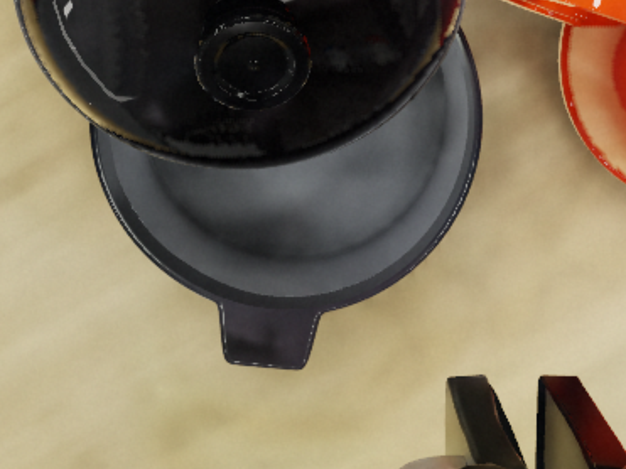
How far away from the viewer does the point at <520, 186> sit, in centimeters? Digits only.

34.1

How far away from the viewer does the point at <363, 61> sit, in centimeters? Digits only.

25.9

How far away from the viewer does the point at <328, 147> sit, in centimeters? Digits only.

28.5

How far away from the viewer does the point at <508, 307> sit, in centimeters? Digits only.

35.1

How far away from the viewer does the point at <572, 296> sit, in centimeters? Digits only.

35.0

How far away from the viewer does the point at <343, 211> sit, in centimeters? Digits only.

34.2

